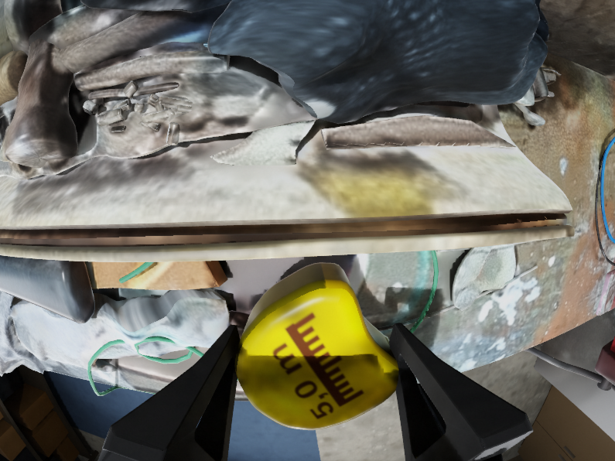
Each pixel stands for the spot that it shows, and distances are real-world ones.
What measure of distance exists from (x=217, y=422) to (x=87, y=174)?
0.14 meters

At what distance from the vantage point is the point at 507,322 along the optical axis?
19.2cm

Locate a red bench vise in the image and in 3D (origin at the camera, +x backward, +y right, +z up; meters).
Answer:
(614, 285), at (-0.190, 0.350, -0.074)

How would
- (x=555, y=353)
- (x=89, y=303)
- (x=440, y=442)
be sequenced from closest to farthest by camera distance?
(x=440, y=442), (x=89, y=303), (x=555, y=353)

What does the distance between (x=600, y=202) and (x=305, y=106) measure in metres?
0.30

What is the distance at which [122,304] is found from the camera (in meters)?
0.17

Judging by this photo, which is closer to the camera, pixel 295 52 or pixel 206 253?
pixel 295 52

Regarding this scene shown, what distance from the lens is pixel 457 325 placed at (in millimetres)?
189

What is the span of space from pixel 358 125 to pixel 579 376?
1878mm

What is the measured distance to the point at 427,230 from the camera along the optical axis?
0.348ft

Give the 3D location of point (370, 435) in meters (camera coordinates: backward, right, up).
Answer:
(-1.371, 0.371, -1.208)

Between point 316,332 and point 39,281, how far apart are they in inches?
6.81

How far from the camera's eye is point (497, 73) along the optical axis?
0.07 m

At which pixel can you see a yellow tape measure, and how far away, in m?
(339, 354), 0.110 m

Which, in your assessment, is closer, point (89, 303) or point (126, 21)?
point (126, 21)

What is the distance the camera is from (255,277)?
0.576 feet

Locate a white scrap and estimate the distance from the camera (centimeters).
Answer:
(255, 145), 12.0 centimeters

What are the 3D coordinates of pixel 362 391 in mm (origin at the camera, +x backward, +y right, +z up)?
(-114, 24, -72)

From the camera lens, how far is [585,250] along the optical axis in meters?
0.18

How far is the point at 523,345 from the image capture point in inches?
7.83
